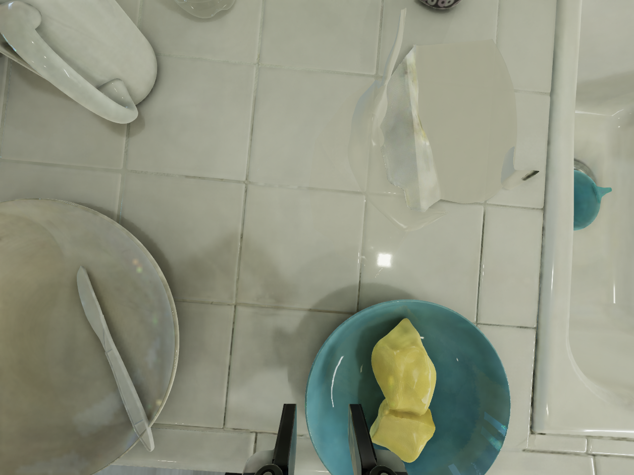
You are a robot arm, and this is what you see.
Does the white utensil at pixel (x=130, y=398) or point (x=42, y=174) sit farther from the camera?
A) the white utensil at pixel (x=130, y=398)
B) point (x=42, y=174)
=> B
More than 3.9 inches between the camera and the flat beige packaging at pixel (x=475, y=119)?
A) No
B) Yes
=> B
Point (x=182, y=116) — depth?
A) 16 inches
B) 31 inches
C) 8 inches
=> C
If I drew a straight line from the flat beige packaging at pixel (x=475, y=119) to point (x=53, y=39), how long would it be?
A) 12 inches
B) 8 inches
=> A
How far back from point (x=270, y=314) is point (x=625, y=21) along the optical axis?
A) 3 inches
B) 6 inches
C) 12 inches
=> A
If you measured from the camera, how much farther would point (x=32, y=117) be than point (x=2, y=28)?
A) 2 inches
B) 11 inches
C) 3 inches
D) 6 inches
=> C
